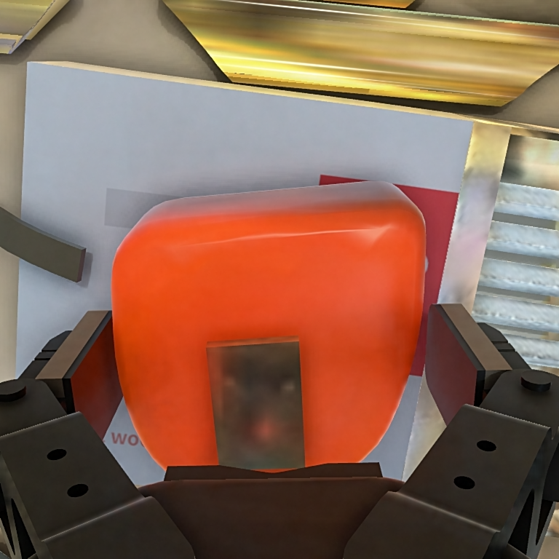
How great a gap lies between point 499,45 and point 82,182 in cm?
11.6

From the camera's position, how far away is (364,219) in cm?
12.6

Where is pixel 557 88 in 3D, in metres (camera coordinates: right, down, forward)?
(0.082, -0.056, 0.181)

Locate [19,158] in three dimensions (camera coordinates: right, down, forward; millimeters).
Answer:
(-79, -37, 187)

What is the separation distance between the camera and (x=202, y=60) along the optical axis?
17.8 centimetres

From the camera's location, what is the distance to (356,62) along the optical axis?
0.170m

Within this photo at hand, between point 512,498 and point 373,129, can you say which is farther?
point 373,129

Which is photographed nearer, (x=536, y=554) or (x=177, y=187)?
(x=536, y=554)

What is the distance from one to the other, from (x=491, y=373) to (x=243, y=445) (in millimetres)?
56

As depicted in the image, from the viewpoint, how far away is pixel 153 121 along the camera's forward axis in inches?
6.05

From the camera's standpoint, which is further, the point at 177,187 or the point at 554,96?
the point at 554,96

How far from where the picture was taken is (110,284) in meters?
0.168

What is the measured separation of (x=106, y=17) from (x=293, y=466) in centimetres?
13.2

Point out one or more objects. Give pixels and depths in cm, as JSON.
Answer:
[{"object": "orange tape measure", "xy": [255, 320], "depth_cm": 13.1}]

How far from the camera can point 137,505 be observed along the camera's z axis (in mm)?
68

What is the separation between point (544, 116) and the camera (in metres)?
0.183

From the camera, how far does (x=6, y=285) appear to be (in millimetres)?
201
